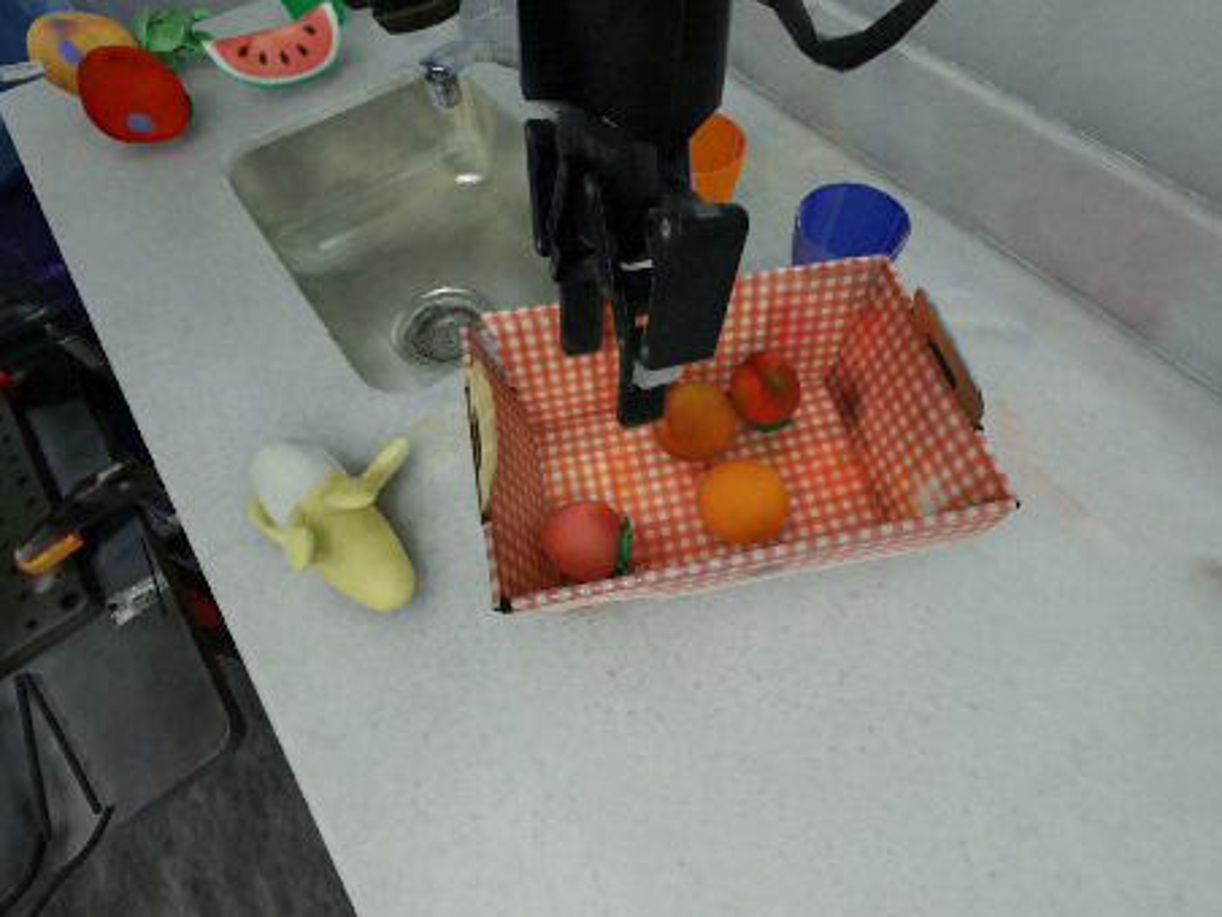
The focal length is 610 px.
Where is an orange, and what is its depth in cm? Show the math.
Position in the image: (693, 415)
Opposite edges: (677, 459), (716, 388)
Apparent span = √((716 - 677)² + (459 - 388)²) = 81 px
Real span ≈ 5.3 cm
Distance = focal length · real span / apparent span = 610 · 5.3 / 81 = 39.9 cm
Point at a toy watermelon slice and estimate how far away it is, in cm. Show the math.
Position in the image: (252, 60)
Opposite edges: (224, 72), (340, 33)
Apparent span = √((340 - 224)² + (72 - 33)²) = 122 px
Real span ≈ 11.9 cm
Distance = focal length · real span / apparent span = 610 · 11.9 / 122 = 59.5 cm
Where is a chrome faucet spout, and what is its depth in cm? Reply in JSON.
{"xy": [447, 55], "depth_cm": 39.3}
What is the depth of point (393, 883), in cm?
31.0
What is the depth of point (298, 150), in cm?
64.0
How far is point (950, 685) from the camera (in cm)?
34.6
